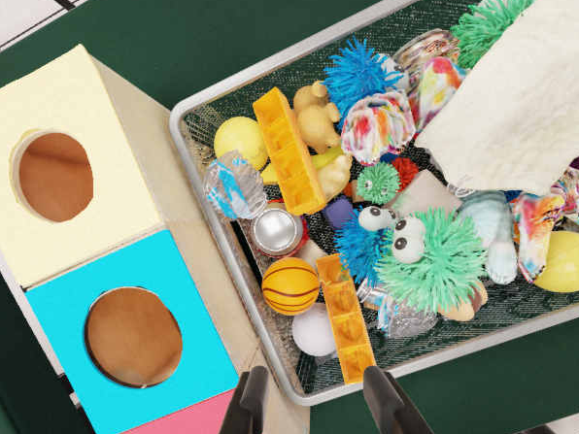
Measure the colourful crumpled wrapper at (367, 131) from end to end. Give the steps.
True size ≈ 6.4 cm
Edge pixels: (341, 138), (412, 120)
Apparent size = √((412 - 341)² + (138 - 120)²) = 73 px
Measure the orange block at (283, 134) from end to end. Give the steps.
True size ≈ 13.1 cm
Edge pixels: (269, 92), (309, 214)
Apparent size = √((309 - 269)² + (214 - 92)²) = 128 px
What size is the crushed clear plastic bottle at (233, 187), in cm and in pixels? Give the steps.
True size ≈ 6.8 cm
Edge pixels: (210, 164), (259, 212)
Apparent size = √((259 - 210)² + (212 - 164)²) = 69 px
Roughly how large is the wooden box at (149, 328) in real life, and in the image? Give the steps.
True size ≈ 13.1 cm
Edge pixels: (113, 249), (185, 406)
Apparent size = √((185 - 113)² + (406 - 249)²) = 173 px
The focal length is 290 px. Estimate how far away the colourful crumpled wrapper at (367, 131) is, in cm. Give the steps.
Distance = focal length × true size / apparent size = 290 × 6.4 / 73 = 25.4 cm
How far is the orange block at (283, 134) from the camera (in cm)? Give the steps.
Distance = focal length × true size / apparent size = 290 × 13.1 / 128 = 29.7 cm
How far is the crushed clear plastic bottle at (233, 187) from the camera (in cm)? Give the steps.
Distance = focal length × true size / apparent size = 290 × 6.8 / 69 = 28.6 cm
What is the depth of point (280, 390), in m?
0.29
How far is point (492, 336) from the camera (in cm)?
27.0
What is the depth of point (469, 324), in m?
0.34
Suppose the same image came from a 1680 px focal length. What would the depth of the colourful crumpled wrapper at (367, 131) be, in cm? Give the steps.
Distance = focal length × true size / apparent size = 1680 × 6.4 / 73 = 147.3 cm
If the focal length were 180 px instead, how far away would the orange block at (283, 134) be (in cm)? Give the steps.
Distance = focal length × true size / apparent size = 180 × 13.1 / 128 = 18.4 cm
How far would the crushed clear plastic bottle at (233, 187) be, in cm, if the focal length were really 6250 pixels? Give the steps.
Distance = focal length × true size / apparent size = 6250 × 6.8 / 69 = 615.9 cm
